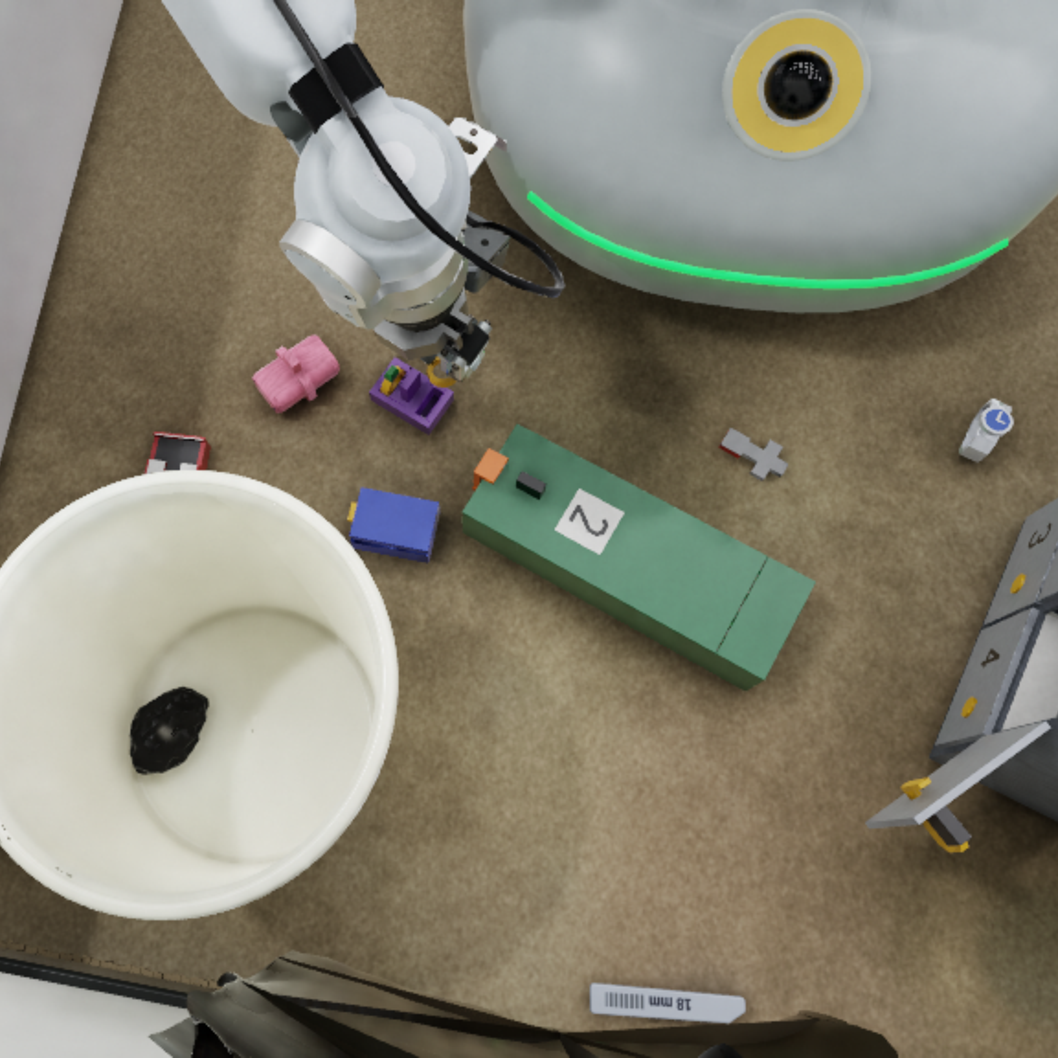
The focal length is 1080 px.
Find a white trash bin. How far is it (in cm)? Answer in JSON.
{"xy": [302, 619], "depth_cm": 89.7}
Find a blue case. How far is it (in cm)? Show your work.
Pixel: (414, 531)
Edges: (349, 515), (435, 533)
Apparent size = sqrt((435 - 349)^2 + (533 - 515)^2) = 88 px
Real size ≈ 7.3 cm
Depth = focal length * real size / apparent size = 1080 * 7.3 / 88 = 89.6 cm
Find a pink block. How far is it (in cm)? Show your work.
Pixel: (302, 377)
Edges: (265, 398), (327, 349)
Apparent size = sqrt((327 - 265)^2 + (398 - 349)^2) = 79 px
Real size ≈ 6.9 cm
Depth = focal length * real size / apparent size = 1080 * 6.9 / 79 = 94.3 cm
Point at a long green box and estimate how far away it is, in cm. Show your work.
Pixel: (671, 548)
Edges: (474, 474), (785, 639)
Apparent size = sqrt((785 - 474)^2 + (639 - 474)^2) = 352 px
Real size ≈ 26.7 cm
Depth = focal length * real size / apparent size = 1080 * 26.7 / 352 = 81.9 cm
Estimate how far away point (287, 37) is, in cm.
52.9
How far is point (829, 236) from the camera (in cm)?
79.9
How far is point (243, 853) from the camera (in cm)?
84.6
